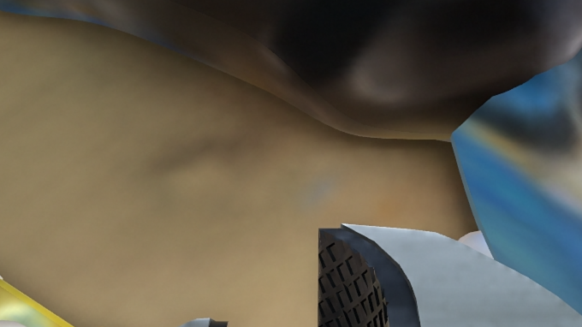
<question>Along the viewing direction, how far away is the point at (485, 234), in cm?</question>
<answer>12.5</answer>
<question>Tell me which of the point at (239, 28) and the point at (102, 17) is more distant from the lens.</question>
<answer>point at (102, 17)</answer>
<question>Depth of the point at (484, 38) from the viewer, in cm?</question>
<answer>11.2</answer>
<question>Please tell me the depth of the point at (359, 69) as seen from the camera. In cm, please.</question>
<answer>12.6</answer>
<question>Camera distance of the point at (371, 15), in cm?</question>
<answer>11.9</answer>
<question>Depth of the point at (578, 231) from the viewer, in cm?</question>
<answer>10.8</answer>
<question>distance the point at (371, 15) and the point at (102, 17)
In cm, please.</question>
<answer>7.4</answer>
